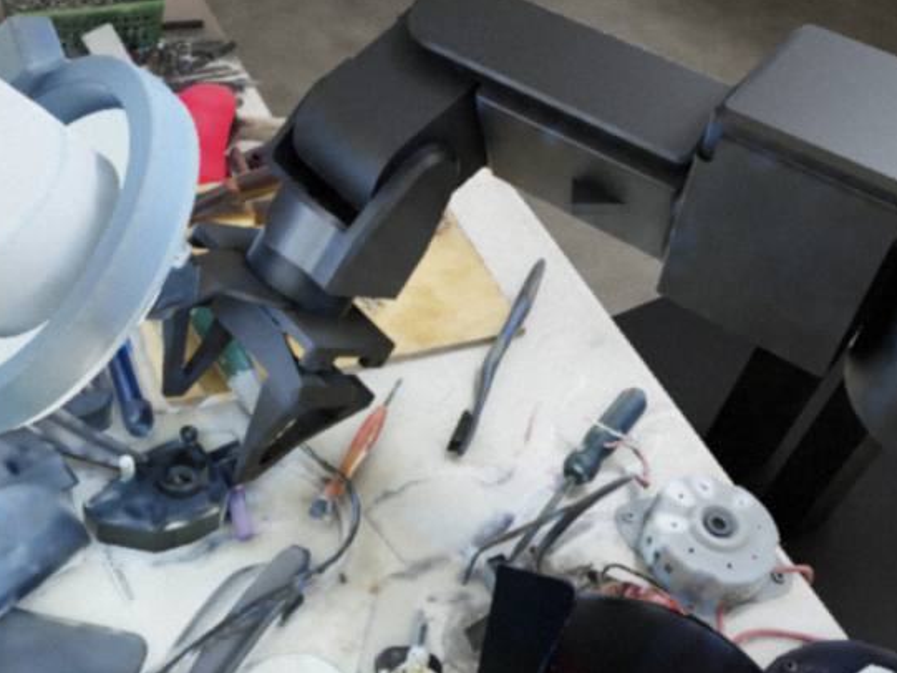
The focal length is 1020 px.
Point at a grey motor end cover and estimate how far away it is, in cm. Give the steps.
Location: (698, 576)
Edge pixels: (673, 479), (735, 606)
Apparent size = sqrt((735 - 673)**2 + (606 - 479)**2) = 141 px
Physical size ~ 7.8 cm
Distance = focal length * physical size / apparent size = 1020 * 7.8 / 141 = 56.4 cm
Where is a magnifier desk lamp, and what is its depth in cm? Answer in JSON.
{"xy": [0, 329], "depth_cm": 32.7}
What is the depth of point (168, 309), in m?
0.435
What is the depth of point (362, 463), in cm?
60.5
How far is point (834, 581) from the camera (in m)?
1.137
